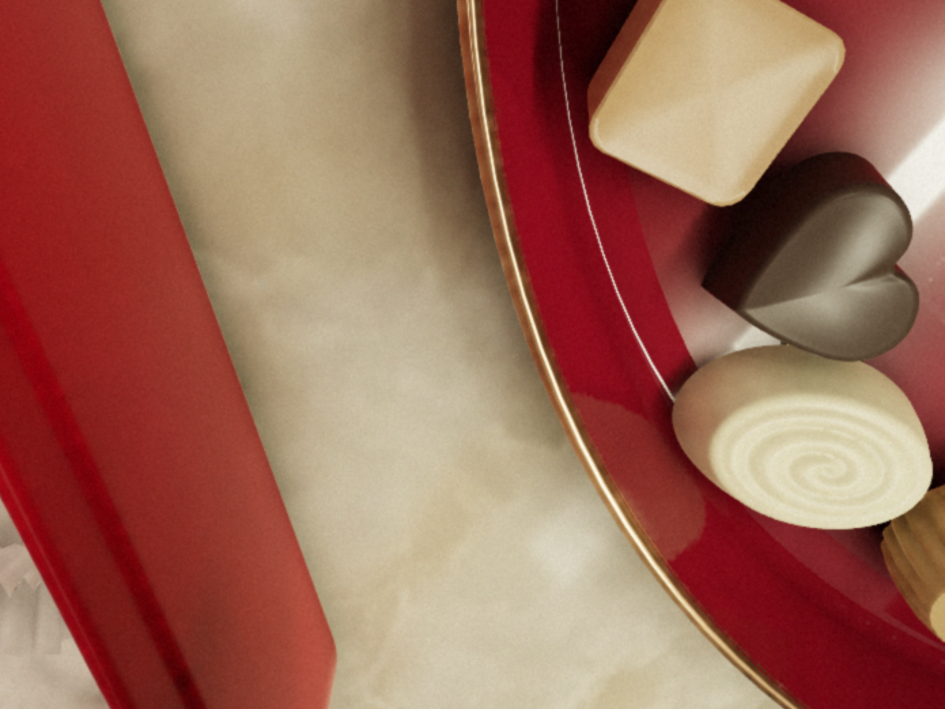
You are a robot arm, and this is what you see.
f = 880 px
<question>Determine whether the dark chocolate at pixel (851, 229) is wider than 6 cm. Return JSON.</question>
<answer>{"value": false}</answer>
